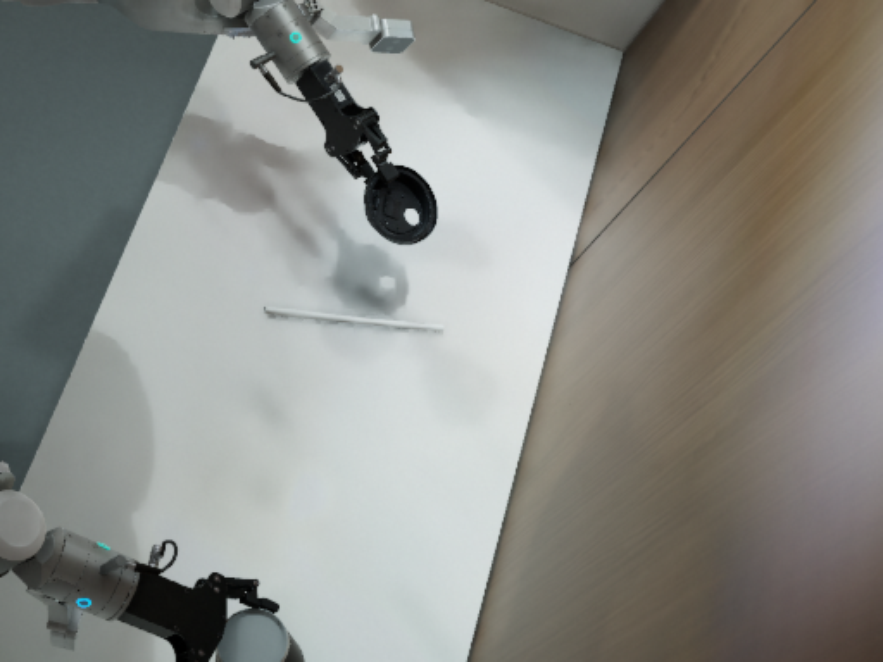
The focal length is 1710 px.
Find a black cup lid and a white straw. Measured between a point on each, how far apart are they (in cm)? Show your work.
Black cup lid: at (392, 228), depth ~ 186.8 cm
White straw: at (297, 312), depth ~ 192.7 cm
Gap in the image plane ~ 14.2 cm
Depth gap = 192.7 - 186.8 = 5.9 cm
Total distance = sqrt(gap in the image plane**2 + depth gap**2) = sqrt(14.2**2 + 5.9**2) = 15.4 cm
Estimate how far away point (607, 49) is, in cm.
229.7
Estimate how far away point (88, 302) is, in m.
2.583
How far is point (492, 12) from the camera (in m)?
2.247
